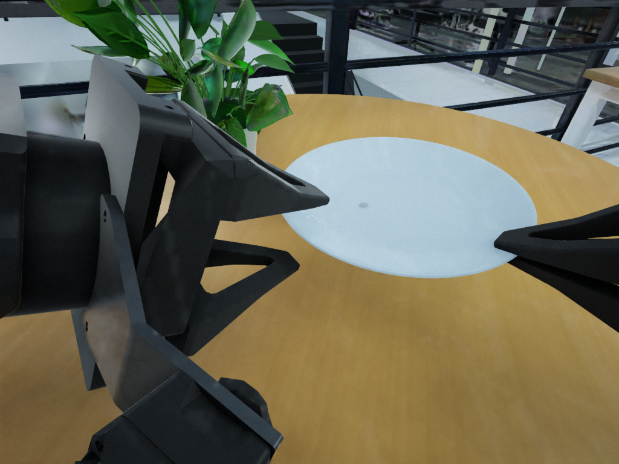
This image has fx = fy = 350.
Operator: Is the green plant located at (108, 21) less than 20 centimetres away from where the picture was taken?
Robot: No.
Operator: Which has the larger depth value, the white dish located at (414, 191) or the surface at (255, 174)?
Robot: The white dish located at (414, 191).
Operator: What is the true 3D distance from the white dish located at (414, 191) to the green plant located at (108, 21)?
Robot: 35.4 centimetres.
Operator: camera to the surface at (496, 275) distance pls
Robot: 39.5 centimetres.
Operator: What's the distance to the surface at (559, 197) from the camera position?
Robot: 53.1 centimetres.
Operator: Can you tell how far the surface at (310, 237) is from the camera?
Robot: 18.5 centimetres.
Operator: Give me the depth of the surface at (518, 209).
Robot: 20.9 centimetres.
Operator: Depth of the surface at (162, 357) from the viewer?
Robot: 7.2 centimetres.
